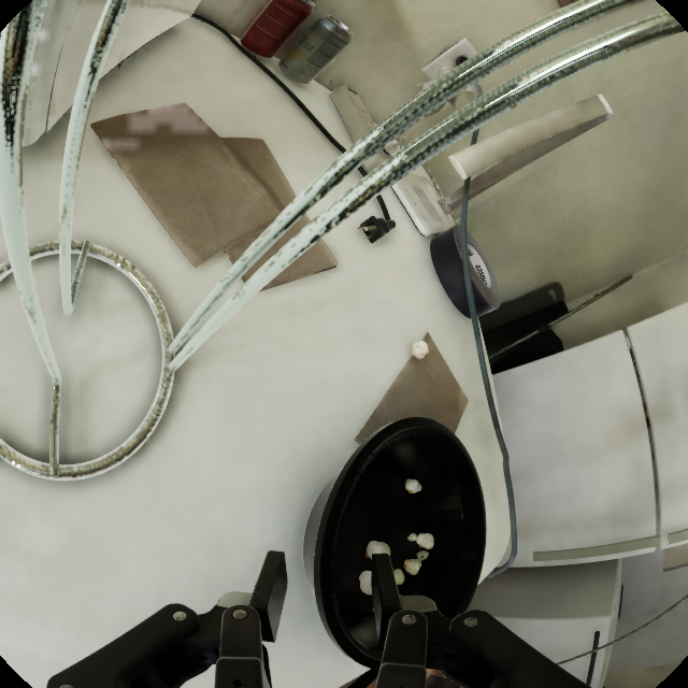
- fingertip centering move for the brown napkin at pixel (x=181, y=197): Left by 11.2 cm, then up by 20.5 cm.
- Gripper-view vertical move to the dark cord at pixel (x=482, y=366): Up.
- gripper-frame offset to the spot at pixel (x=228, y=266): Left by 7.6 cm, then up by 15.3 cm, then forward by 9.6 cm.
- the spot at pixel (x=310, y=334) offset from gripper (L/R): Left by 2.0 cm.
